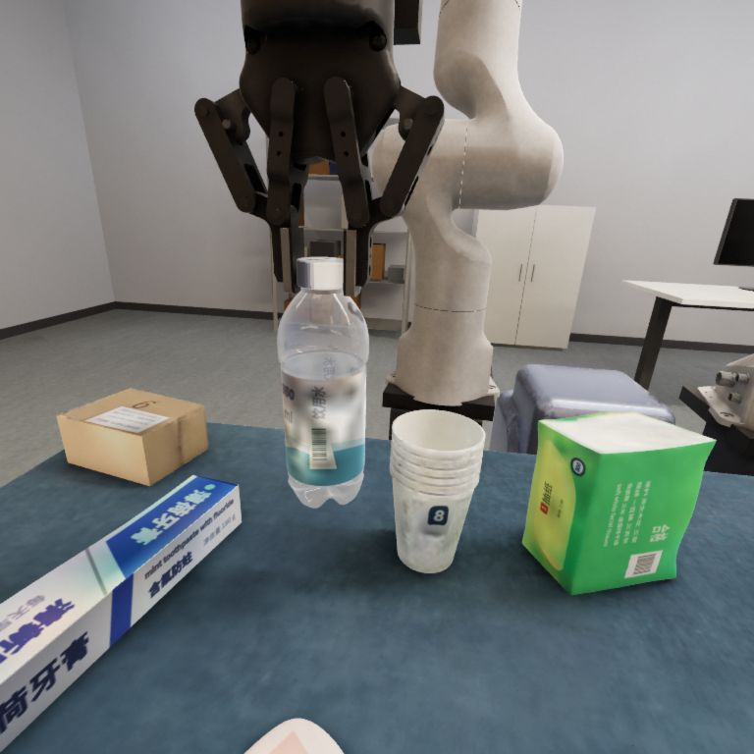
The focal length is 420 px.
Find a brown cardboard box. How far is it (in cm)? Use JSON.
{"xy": [101, 440], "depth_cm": 44.7}
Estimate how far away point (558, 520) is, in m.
0.339
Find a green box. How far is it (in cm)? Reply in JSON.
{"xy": [590, 475], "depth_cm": 30.4}
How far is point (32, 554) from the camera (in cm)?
35.3
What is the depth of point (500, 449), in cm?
80.6
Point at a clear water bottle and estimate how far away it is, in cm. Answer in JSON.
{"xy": [320, 412], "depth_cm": 25.7}
